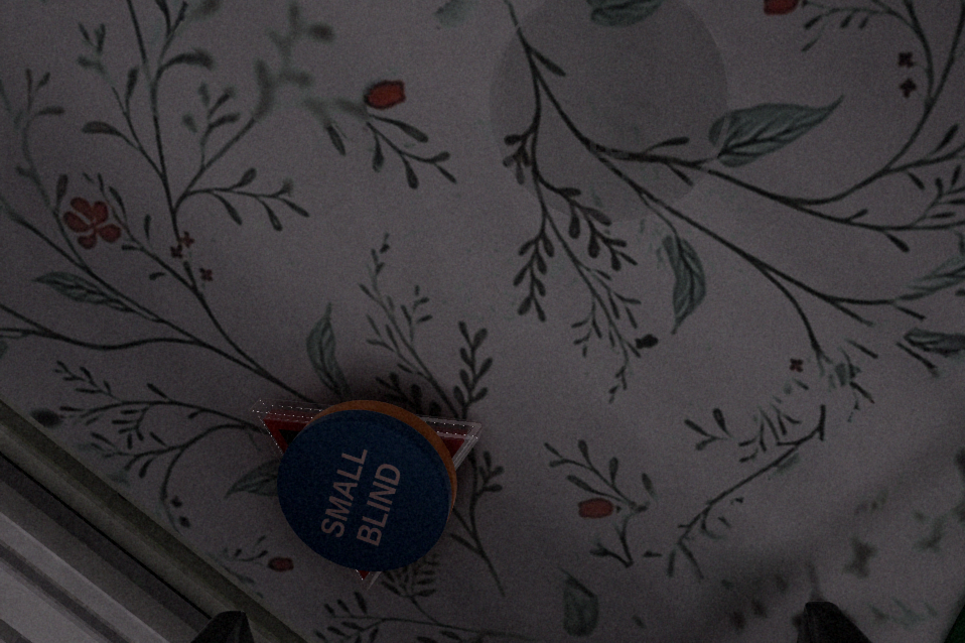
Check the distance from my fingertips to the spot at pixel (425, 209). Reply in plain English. It's 14 centimeters.
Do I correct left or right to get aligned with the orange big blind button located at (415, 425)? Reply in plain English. The orange big blind button located at (415, 425)? left.
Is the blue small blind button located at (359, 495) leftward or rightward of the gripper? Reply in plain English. Left.
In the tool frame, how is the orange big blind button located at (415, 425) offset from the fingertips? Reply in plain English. The fingertips will meet the orange big blind button located at (415, 425) after a gripper-frame move of 3 centimeters to the left, 6 centimeters down and 11 centimeters forward.
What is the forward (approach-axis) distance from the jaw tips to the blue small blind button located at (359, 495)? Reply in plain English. 10 centimeters.
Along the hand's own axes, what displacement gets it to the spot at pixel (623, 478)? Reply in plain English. Measured from the fingertips in the gripper's own frame, the spot at pixel (623, 478) lies 3 centimeters to the right, 8 centimeters down and 11 centimeters forward.
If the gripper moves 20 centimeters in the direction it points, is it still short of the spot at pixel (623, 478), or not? no
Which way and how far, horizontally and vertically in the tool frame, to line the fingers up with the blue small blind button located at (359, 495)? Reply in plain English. It's 4 centimeters to the left and 8 centimeters down in the gripper's frame.
